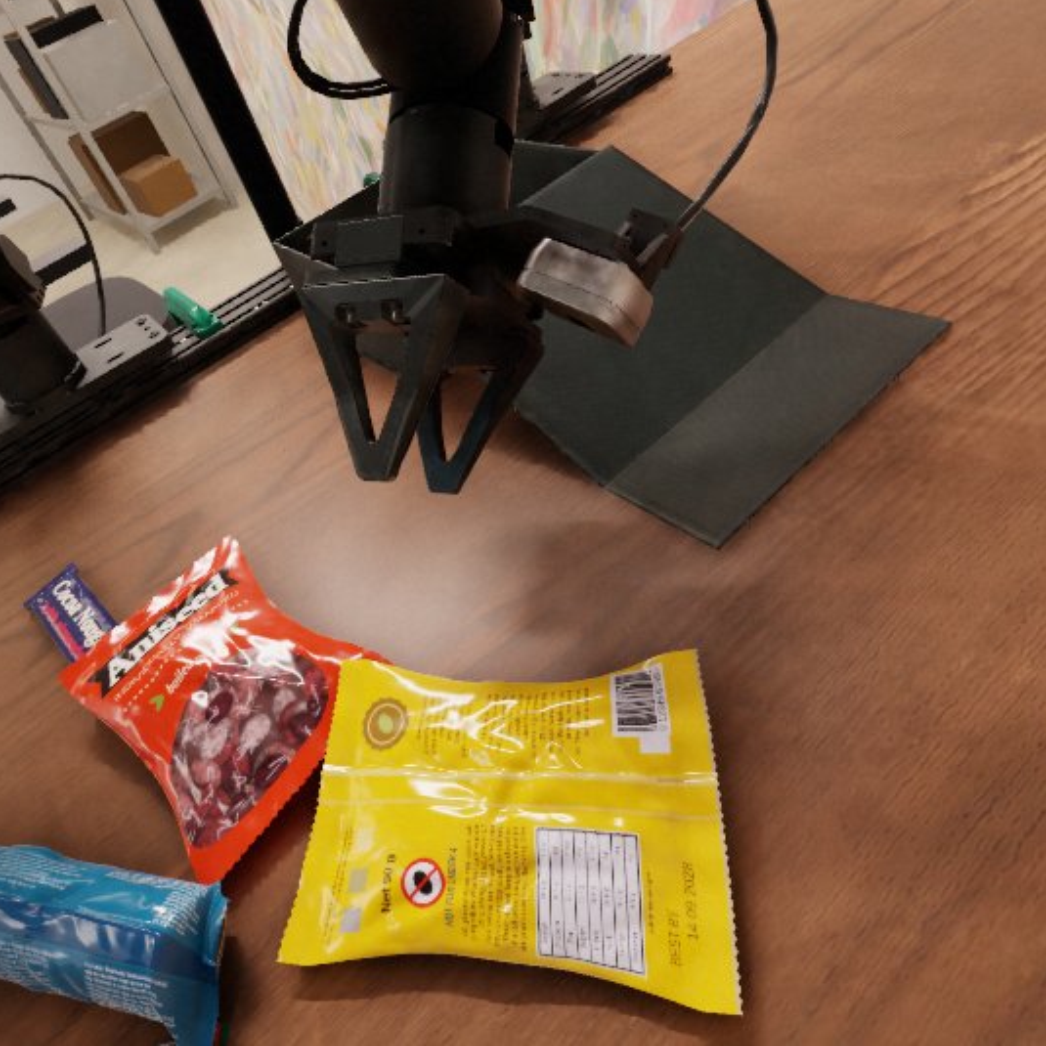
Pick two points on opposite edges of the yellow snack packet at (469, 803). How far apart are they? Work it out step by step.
True size ≈ 15.3 cm
Edge pixels: (320, 786), (723, 833)
Size in the image = sqrt((723 - 320)^2 + (833 - 786)^2) = 406 px
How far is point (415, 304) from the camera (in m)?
0.28
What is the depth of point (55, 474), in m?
0.59
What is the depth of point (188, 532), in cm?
48.3
